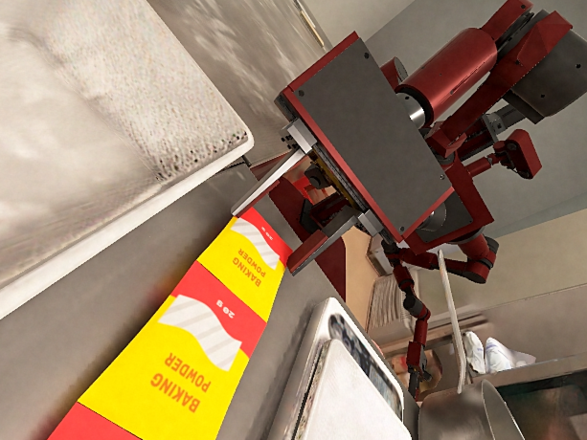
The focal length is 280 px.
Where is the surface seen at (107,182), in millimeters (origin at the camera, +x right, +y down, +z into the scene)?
(-110, -25, 180)

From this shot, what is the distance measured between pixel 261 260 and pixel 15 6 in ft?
0.683

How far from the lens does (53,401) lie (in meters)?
0.128

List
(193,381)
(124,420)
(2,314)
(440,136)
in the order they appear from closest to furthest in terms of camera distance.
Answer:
(2,314)
(124,420)
(193,381)
(440,136)

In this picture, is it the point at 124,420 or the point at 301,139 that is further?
the point at 301,139

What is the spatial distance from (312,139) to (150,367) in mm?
164

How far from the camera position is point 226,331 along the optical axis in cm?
17.6

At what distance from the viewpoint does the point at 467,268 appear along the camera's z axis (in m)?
0.997

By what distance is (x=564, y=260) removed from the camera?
4.542ft

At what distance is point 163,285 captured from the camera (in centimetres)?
18.1

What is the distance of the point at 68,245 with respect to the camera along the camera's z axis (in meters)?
0.152

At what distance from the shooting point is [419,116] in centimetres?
21.8

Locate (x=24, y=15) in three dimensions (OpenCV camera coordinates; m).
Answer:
(-0.155, -0.121, 0.171)

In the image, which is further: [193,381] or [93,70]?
[93,70]

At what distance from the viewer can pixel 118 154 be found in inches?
7.62

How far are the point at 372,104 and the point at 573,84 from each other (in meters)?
0.173

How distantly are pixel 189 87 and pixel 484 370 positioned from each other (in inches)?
60.05
